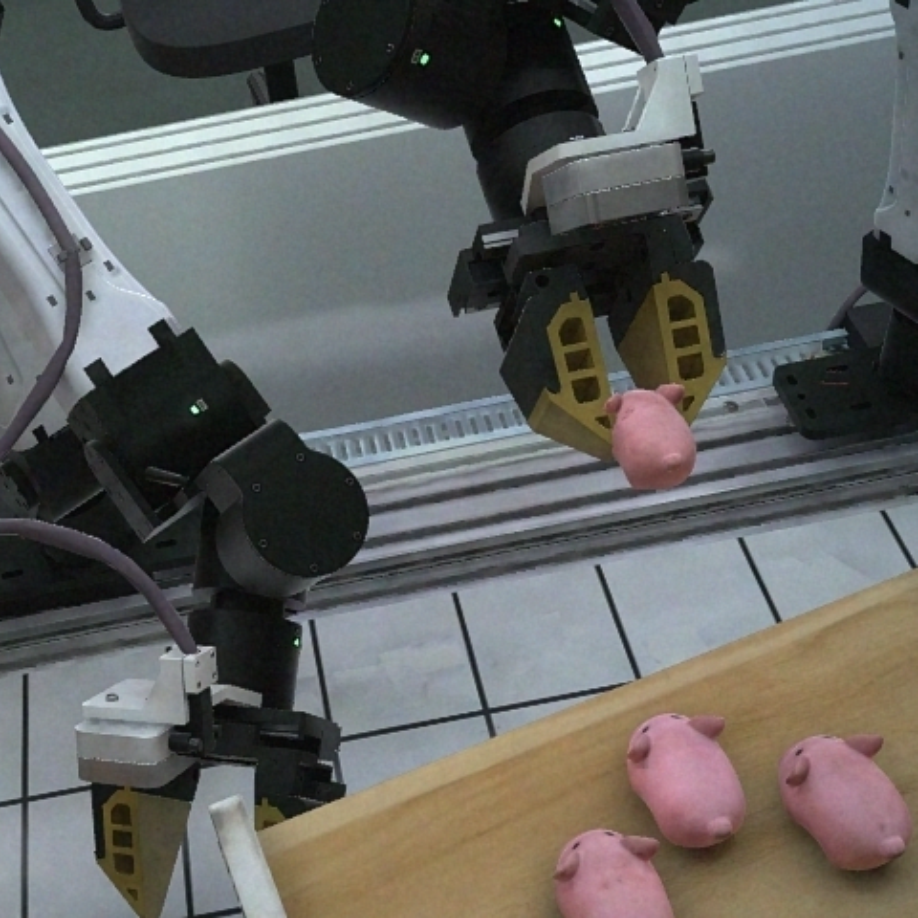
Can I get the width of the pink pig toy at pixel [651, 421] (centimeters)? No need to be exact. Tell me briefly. In reality, the pink pig toy at pixel [651, 421] is 3 centimeters wide.
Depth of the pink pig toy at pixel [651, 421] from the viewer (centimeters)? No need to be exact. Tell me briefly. In camera coordinates, the pink pig toy at pixel [651, 421] has a depth of 52 centimeters.
